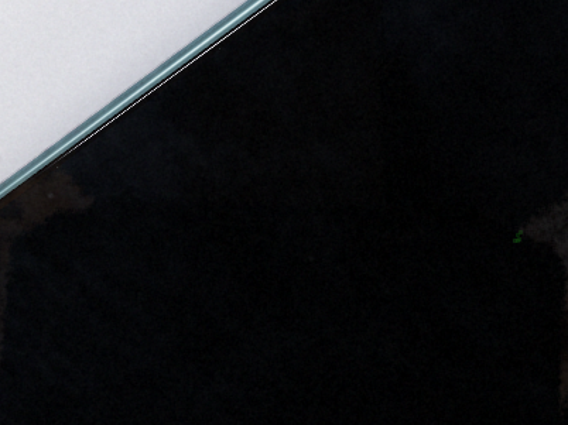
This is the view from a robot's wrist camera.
distance from camera to the point at (178, 336)? Use millimetres.
Answer: ~68 millimetres.
What is the depth value of the point at (424, 414)? Use millimetres.
Answer: ~72 millimetres.
What distance is the point at (303, 397) from the camera at? Use millimetres.
Answer: ~71 millimetres.
How far back from the lens is the point at (558, 211)? Use millimetres.
Answer: ~62 millimetres.
does the point at (270, 219) sit further than 42 millimetres away from the lens
True or false?
Answer: True.
I need to know if the point at (93, 9) is closer than 50 millimetres to the camera. True or false?
Answer: False.
